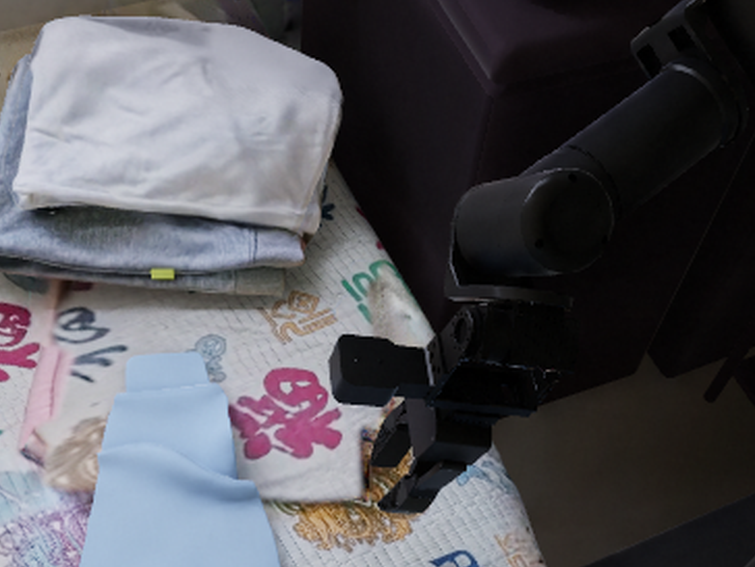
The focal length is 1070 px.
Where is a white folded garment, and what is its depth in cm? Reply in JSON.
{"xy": [247, 106], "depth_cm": 120.7}
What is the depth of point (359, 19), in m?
1.300
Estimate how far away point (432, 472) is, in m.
0.898
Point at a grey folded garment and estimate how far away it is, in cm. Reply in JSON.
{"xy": [200, 241], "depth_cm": 118.7}
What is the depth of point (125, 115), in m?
1.180
